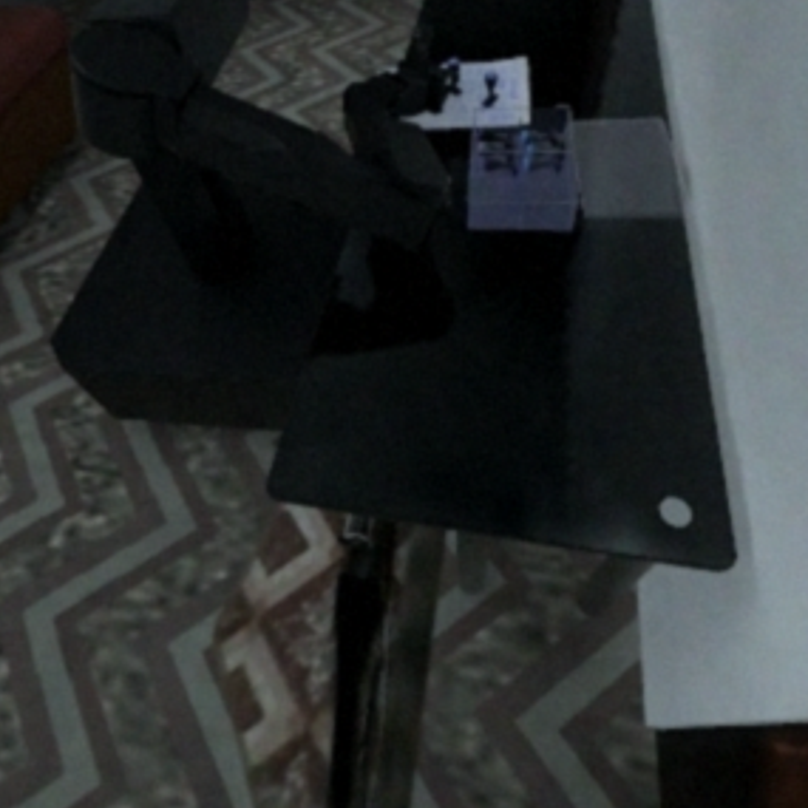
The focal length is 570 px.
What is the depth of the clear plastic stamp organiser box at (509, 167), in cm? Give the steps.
True span ≈ 16.1 cm
Opposite edges: (471, 167), (574, 167)
Span in pixels = 574 − 471 = 103 px
Depth = focal length × true span / span in pixels = 570 × 16.1 / 103 = 89.1 cm
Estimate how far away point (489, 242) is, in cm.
84.3
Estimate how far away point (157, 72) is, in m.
0.647
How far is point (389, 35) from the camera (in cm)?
220.2
